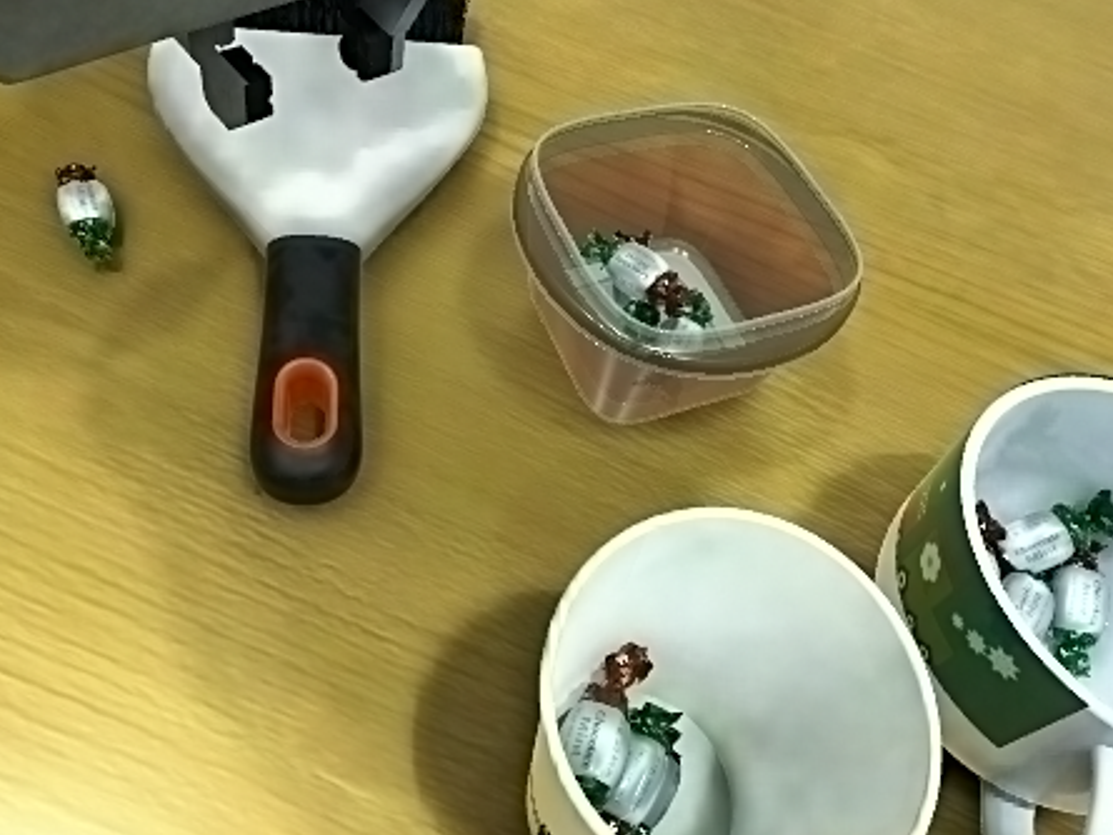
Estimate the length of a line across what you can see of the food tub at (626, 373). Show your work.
Physical size ≈ 11.8 cm
Edge pixels: (530, 293), (835, 207)
Size in the image = √((835 - 530)² + (293 - 207)²) = 317 px
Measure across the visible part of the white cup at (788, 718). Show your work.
Physical size ≈ 8.8 cm
Edge pixels: (540, 705), (939, 726)
Size in the image = √((939 - 540)² + (726 - 705)²) = 400 px
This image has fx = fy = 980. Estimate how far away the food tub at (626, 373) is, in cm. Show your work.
Distance from the camera = focal length × physical size / size in the image = 980 × 11.8 / 317 = 36.5 cm
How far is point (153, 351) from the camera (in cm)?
36.1
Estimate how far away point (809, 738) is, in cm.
25.9
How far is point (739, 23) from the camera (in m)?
0.556
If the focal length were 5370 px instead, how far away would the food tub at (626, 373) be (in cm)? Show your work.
Distance from the camera = focal length × physical size / size in the image = 5370 × 11.8 / 317 = 199.9 cm
